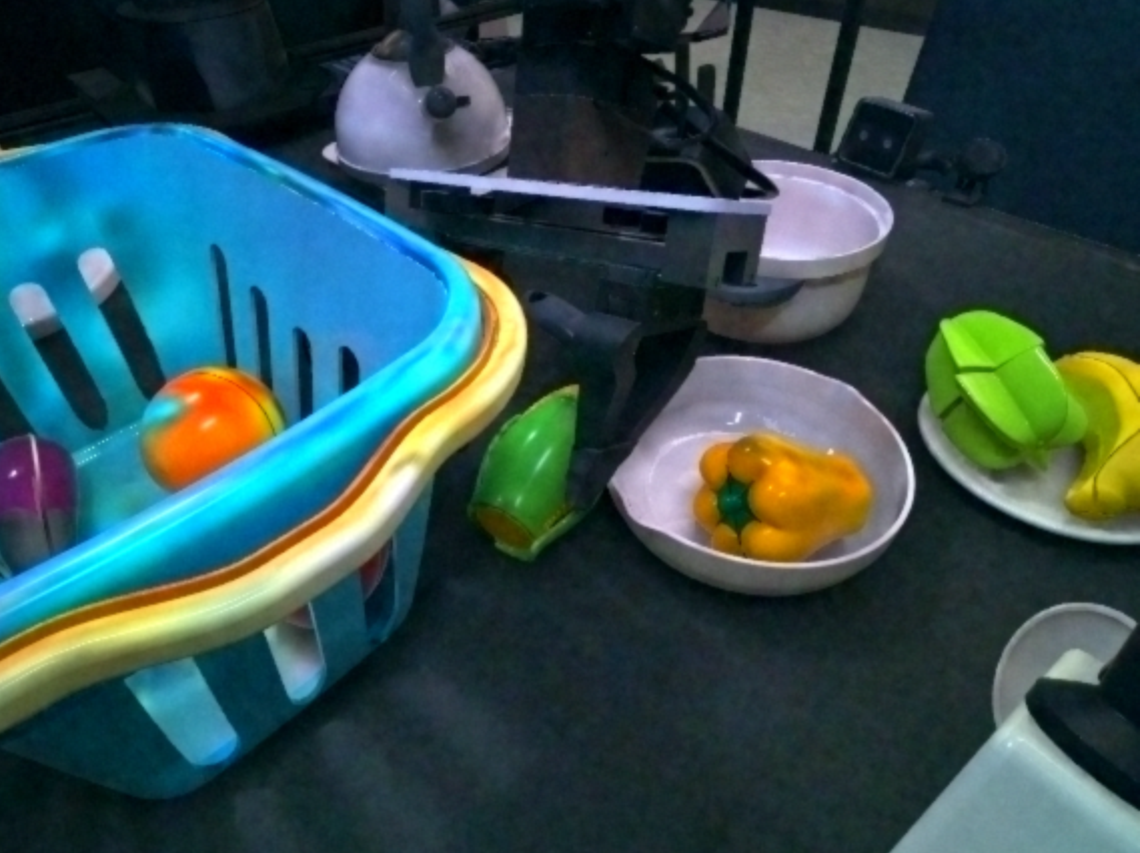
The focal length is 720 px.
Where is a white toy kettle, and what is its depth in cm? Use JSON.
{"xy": [463, 111], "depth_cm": 46.4}
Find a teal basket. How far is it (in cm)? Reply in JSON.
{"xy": [185, 615], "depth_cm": 12.5}
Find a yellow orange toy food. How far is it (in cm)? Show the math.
Position in the image: (798, 509)
Edges: (731, 491), (867, 518)
Span in pixels = √((867 − 731)² + (518 − 491)²) = 139 px
Physical span ≈ 5.1 cm
Distance from the camera = focal length × physical span / span in pixels = 720 × 5.1 / 139 = 26.4 cm
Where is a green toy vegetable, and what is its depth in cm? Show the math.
Position in the image: (986, 433)
Edges: (960, 451), (1063, 380)
Span in pixels = √((1063 − 960)² + (451 − 380)²) = 125 px
Physical span ≈ 4.7 cm
Distance from the camera = focal length × physical span / span in pixels = 720 × 4.7 / 125 = 27.1 cm
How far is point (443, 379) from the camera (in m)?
0.176
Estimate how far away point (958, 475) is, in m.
0.293
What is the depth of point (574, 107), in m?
0.242
